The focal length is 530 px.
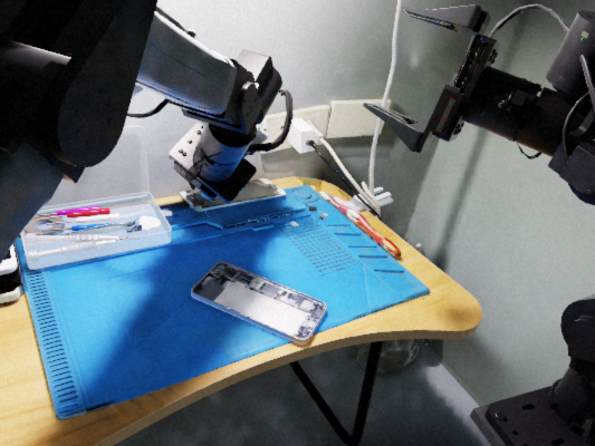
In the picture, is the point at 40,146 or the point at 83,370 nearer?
the point at 40,146

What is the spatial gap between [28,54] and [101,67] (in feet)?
0.140

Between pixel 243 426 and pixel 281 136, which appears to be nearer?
pixel 281 136

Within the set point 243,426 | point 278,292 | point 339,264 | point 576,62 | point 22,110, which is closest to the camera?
point 22,110

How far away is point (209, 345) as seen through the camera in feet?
1.863

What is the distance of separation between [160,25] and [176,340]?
0.325 meters

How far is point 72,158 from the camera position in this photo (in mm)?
316

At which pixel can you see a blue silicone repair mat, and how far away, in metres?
(96,322), 0.572 metres

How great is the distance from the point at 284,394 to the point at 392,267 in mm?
458

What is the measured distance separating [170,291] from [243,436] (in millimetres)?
462

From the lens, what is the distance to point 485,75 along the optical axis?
0.506m

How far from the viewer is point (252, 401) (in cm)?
103.0

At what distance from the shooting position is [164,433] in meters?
0.948

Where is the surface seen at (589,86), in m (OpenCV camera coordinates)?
(0.240, -0.112, 0.437)

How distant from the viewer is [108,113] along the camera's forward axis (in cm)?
33.5

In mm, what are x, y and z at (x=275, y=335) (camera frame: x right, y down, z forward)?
(-25, 125, 593)

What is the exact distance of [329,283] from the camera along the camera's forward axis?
0.681 metres

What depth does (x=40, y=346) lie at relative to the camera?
1.745ft

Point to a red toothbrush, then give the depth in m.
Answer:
(378,238), 0.766 m
